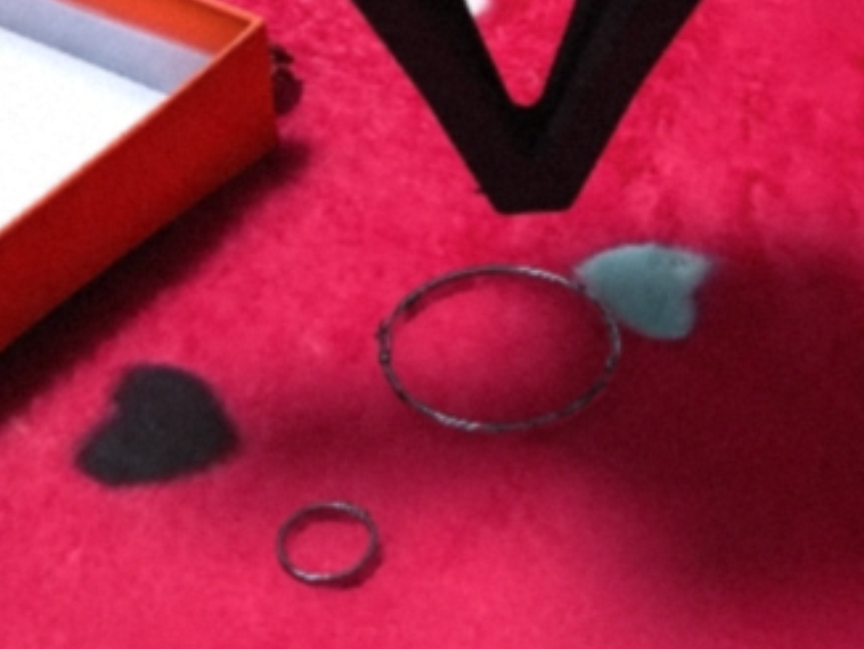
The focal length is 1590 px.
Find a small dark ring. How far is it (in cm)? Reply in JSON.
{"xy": [327, 578], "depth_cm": 28.4}
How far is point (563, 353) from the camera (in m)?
0.33
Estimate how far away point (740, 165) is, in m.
0.38
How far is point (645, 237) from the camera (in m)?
0.36
